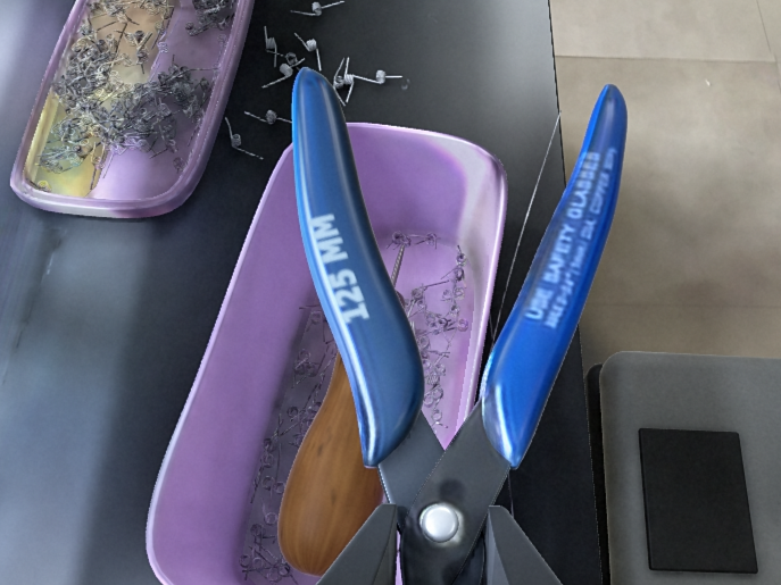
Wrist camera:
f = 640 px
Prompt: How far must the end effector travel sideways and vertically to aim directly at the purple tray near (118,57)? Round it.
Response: left 5 inches, up 3 inches

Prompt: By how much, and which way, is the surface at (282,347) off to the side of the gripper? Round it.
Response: left 2 inches

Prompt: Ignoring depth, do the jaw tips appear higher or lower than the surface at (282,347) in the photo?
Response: lower

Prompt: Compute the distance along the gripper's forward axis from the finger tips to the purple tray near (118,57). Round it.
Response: 8 inches

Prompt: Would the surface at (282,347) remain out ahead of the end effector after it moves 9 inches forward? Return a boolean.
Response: false

